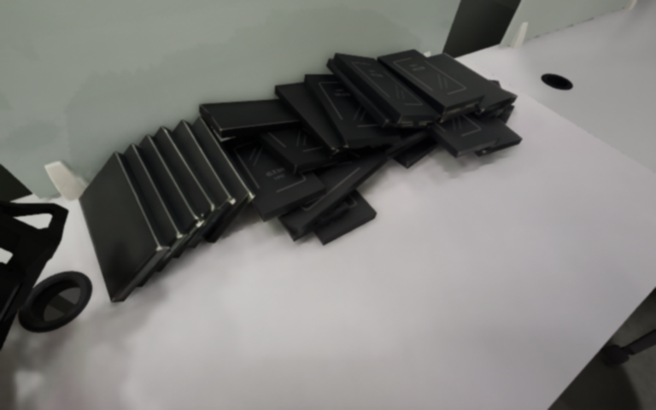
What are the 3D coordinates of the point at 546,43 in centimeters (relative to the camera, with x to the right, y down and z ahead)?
(64.2, -47.7, 90.2)

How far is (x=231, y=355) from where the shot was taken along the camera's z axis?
33.8 centimetres

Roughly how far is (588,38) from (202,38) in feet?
3.735

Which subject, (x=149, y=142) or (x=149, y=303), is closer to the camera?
(x=149, y=303)

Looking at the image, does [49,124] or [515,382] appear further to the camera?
[49,124]

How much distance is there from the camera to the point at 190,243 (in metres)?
0.399

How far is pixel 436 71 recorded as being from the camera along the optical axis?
56.0 cm

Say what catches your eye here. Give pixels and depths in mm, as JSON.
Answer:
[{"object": "black cable hole cover", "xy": [33, 306], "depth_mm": 359}, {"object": "heaped black box", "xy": [366, 99], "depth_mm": 471}]

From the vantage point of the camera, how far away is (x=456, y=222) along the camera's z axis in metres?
0.471

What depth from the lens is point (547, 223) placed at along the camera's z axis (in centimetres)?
48.1

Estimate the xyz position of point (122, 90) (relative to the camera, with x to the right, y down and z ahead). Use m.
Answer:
(-0.269, -0.150, 0.401)

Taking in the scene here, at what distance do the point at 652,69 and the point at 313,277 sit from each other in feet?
3.633

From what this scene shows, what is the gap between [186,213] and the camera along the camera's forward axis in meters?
0.373

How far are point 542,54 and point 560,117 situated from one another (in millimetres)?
311

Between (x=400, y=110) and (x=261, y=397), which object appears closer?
(x=261, y=397)

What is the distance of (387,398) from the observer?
322mm

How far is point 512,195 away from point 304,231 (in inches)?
14.31

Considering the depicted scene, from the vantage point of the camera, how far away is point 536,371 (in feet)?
1.140
